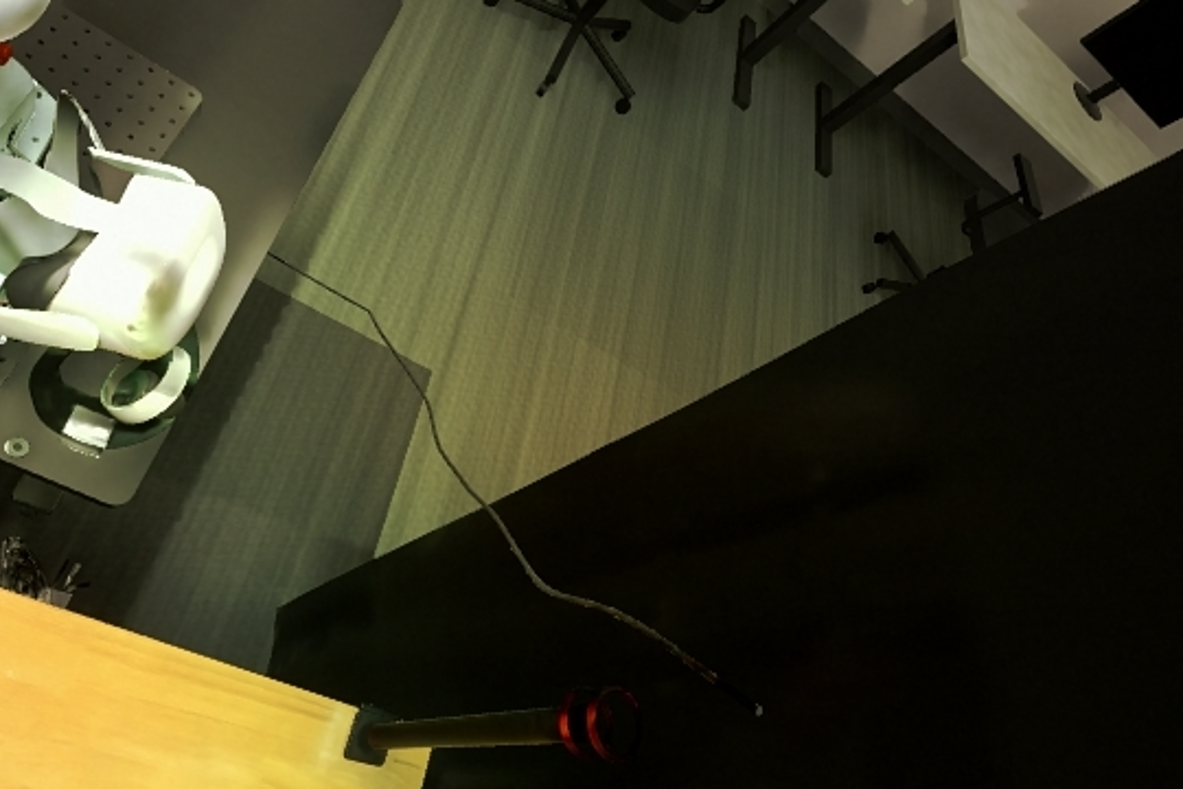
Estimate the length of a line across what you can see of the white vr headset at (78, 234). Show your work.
Physical size: about 19.4 cm
Endpoints: (8, 337), (131, 158)
Size in pixels = sqrt((131 - 8)^2 + (337 - 158)^2) = 217 px
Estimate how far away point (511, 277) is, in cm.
235.1
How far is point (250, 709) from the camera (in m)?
0.76
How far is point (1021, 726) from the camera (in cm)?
41.4
